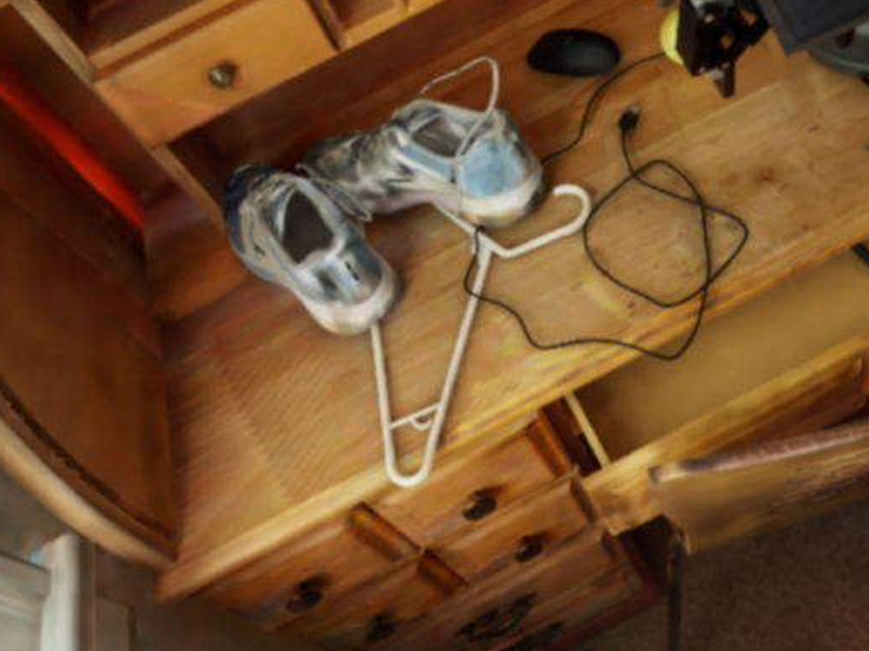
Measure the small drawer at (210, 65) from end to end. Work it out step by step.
Physical size ≈ 20.6 cm
Edge pixels: (118, 113), (319, 9)
Size in the image = √((319 - 118)² + (113 - 9)²) = 226 px
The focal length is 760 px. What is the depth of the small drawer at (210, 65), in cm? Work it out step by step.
Distance from the camera = focal length · physical size / size in the image = 760 · 20.6 / 226 = 69.3 cm
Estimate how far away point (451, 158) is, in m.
0.690
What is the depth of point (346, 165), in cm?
77.3
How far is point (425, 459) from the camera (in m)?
0.610
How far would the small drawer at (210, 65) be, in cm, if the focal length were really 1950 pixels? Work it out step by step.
Distance from the camera = focal length · physical size / size in the image = 1950 · 20.6 / 226 = 177.7 cm
